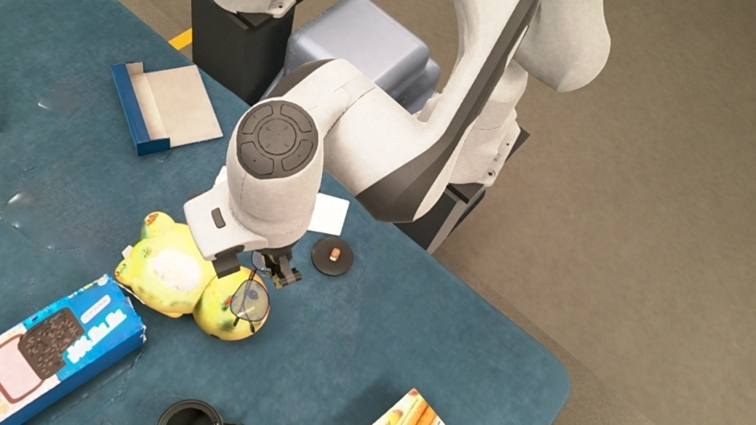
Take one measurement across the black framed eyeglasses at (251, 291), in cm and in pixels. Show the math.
Physical size ≈ 4.3 cm
Edge pixels: (239, 286), (269, 299)
Size in the image = √((269 - 239)² + (299 - 286)²) = 33 px
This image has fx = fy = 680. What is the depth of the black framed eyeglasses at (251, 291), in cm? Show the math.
Depth = focal length · physical size / size in the image = 680 · 4.3 / 33 = 88.6 cm
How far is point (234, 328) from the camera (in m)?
0.90
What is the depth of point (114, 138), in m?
1.07
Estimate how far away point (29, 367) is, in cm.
83.1
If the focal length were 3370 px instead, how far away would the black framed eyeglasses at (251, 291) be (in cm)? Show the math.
Depth = focal length · physical size / size in the image = 3370 · 4.3 / 33 = 439.1 cm
